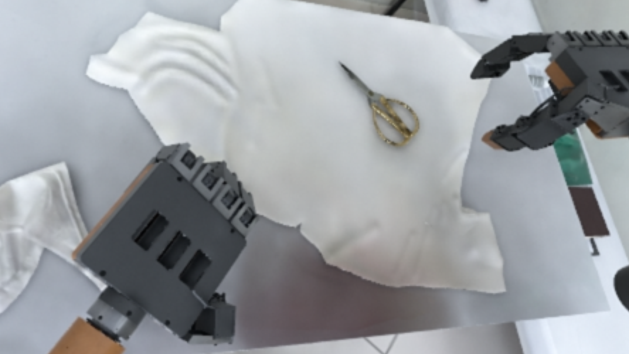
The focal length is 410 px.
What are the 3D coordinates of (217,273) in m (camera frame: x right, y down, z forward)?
(-0.100, 0.098, 0.396)

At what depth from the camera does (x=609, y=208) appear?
1.555m

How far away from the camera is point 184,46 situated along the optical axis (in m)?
0.642

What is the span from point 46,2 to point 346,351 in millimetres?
1232

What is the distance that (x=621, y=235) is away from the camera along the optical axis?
1518 mm

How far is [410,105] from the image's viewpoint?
81.8cm

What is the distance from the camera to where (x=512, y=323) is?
1.699 m

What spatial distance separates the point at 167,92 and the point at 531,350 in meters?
1.200

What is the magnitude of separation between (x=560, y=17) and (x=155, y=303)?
187.6 cm

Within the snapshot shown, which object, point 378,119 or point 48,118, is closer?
point 48,118

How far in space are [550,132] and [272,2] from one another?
49.1 cm

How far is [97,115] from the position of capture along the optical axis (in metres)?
0.541

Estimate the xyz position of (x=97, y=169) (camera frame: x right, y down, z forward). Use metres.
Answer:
(-0.291, -0.011, 0.512)

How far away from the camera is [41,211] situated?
44.5 cm

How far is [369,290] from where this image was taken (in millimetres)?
627

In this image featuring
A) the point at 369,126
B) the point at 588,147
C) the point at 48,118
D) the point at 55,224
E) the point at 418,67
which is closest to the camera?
the point at 55,224

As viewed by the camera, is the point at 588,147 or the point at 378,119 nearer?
the point at 378,119
